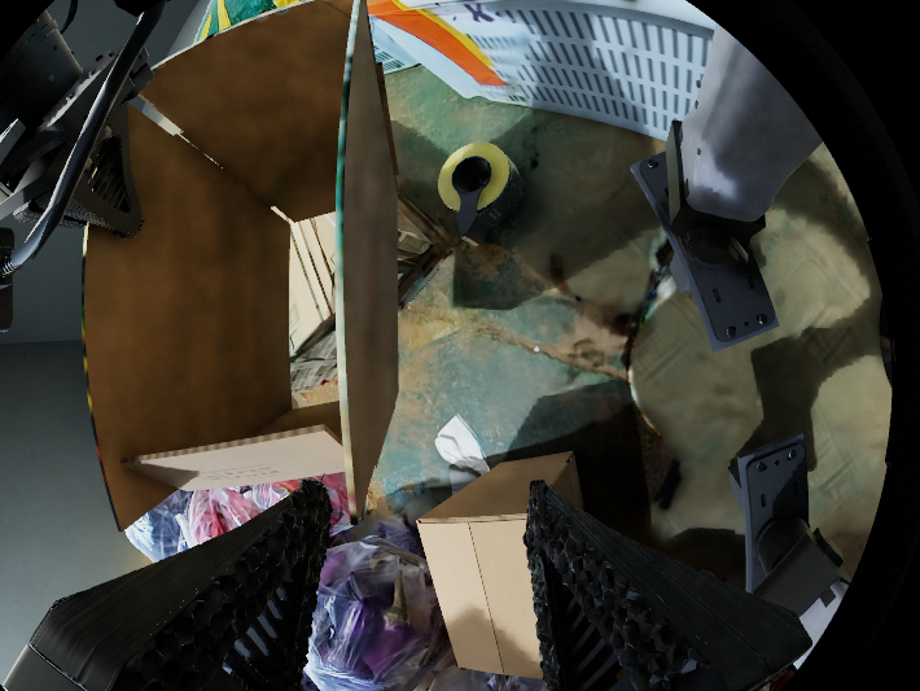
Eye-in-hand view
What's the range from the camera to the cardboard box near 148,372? 17.9 cm
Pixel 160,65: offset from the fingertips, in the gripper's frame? Left 14.7 cm, up 18.3 cm and forward 8.8 cm
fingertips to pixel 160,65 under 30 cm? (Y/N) Y
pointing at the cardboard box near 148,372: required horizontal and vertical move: Left 17.3 cm and up 0.1 cm
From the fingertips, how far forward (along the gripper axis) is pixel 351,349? 5.6 cm
